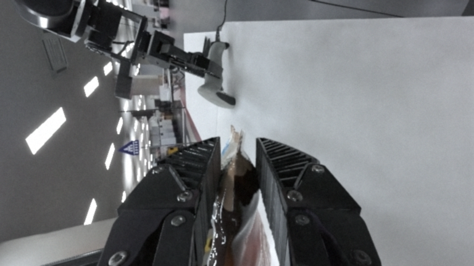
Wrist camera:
Compute the x-y correction (gripper frame, no approach) needed to point the gripper at the light grey handheld scanner @ <213, 92>.
A. 5.6 centimeters left and 1.5 centimeters up
B. 5.6 centimeters right and 1.5 centimeters up
A
How far forward is the light grey handheld scanner @ <213, 92>, measured from the fingertips along where the gripper points?
A. 34.2 centimeters
B. 145.0 centimeters
C. 55.4 centimeters
D. 89.6 centimeters
A
